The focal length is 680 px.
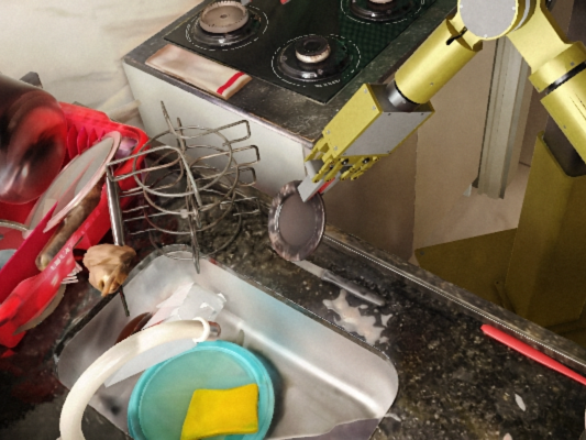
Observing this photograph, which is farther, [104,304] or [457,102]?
[457,102]

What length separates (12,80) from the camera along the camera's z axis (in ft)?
3.546

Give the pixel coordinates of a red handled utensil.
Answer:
(538, 358)

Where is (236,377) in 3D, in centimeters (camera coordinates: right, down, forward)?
(-8.5, 23.8, 102.1)

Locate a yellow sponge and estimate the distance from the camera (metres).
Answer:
[210, 413], 0.975 metres

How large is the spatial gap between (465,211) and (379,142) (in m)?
1.557

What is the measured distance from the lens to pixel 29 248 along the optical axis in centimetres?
98.7

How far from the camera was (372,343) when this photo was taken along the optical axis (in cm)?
94.6

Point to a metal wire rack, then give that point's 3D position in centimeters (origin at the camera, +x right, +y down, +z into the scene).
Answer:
[236, 165], at (-8.9, -8.6, 107.3)

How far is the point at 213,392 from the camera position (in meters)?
1.000

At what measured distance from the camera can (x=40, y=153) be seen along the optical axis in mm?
1109

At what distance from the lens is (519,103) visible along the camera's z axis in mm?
2002

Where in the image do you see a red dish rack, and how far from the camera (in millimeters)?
[19,275], 977 millimeters

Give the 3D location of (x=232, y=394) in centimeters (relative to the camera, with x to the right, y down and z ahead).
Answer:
(-8.8, 25.4, 98.9)

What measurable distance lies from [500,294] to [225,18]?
3.114 ft

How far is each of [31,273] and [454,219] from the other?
61.95 inches

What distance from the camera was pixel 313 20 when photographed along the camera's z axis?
1.545 metres

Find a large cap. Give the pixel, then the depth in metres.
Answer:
[286, 226], 0.948 metres

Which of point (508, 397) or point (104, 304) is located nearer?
point (508, 397)

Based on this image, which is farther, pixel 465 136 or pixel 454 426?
pixel 465 136

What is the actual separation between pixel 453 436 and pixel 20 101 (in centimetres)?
79.2

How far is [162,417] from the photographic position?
99.1 centimetres
